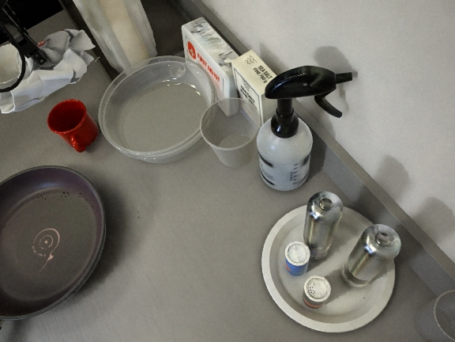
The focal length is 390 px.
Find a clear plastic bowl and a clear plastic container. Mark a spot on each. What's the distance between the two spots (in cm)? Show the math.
Clear plastic bowl: at (159, 89), depth ~ 93.3 cm
Clear plastic container: at (231, 135), depth ~ 86.6 cm
Gap across the image ~ 20.7 cm
Depth gap = 93.3 - 86.6 = 6.7 cm
Straight-line distance = sqrt(gap across the image**2 + depth gap**2) = sqrt(20.7**2 + 6.7**2) = 21.8 cm
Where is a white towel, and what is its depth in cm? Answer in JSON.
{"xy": [43, 83], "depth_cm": 65.5}
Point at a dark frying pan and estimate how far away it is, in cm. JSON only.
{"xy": [42, 243], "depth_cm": 81.9}
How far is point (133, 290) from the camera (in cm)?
74.8
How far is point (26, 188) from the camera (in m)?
0.868
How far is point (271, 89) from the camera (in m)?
0.564
